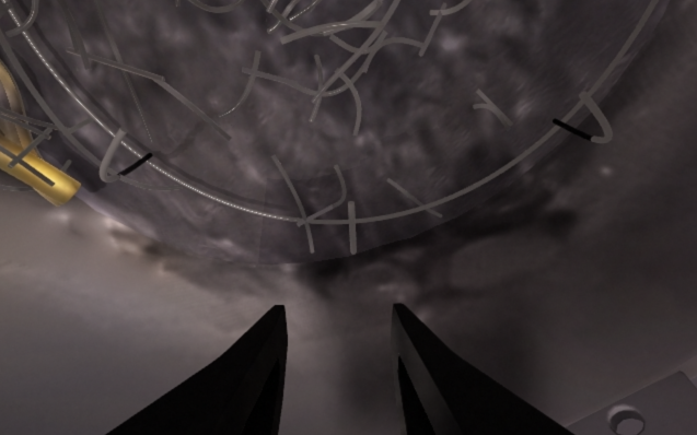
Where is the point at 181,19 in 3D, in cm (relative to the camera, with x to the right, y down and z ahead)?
(-6.4, -7.6, 15.4)

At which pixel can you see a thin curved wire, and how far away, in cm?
(605, 125), 11.6 cm

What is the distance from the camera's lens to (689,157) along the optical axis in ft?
0.517

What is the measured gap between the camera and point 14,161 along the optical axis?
0.146 meters

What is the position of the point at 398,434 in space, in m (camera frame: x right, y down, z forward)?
(0.022, 0.094, 0.166)

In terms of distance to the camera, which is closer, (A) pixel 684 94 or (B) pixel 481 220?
(A) pixel 684 94

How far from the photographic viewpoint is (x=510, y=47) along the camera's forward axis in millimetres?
170

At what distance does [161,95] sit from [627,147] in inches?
8.09

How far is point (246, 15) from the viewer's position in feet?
0.507

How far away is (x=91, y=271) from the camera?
0.187 metres

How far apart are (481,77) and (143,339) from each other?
19.4 cm

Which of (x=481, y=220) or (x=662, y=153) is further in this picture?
(x=481, y=220)

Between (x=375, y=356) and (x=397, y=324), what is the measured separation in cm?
10.1

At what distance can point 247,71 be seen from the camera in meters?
0.139

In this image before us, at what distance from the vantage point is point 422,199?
214 mm

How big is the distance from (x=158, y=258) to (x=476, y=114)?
0.582 feet

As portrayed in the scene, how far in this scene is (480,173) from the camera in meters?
0.207

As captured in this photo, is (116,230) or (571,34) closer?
(571,34)
